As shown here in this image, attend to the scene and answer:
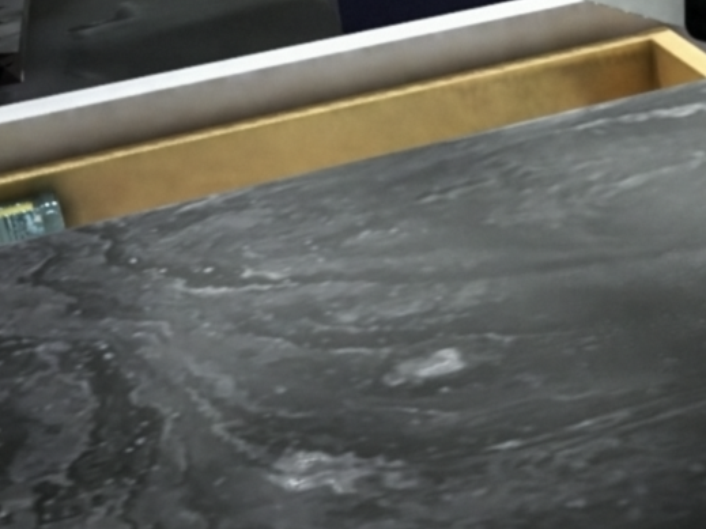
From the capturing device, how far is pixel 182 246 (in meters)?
0.349

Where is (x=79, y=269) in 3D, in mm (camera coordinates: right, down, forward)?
(-65, 1, 346)

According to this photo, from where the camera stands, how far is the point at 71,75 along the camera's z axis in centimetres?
69.0

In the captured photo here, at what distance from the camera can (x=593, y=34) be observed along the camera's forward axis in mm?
622

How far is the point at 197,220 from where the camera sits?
1.181 feet

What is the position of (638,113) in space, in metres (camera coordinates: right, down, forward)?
(0.080, -0.042, 0.380)

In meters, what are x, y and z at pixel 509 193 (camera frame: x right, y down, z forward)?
(0.040, -0.018, 0.349)

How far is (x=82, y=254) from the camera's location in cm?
35.3

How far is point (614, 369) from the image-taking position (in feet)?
0.908

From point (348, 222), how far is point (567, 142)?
0.067 metres

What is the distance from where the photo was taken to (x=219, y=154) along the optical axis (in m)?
0.591

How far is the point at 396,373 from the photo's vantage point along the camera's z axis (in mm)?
287

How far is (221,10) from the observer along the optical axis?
0.751m
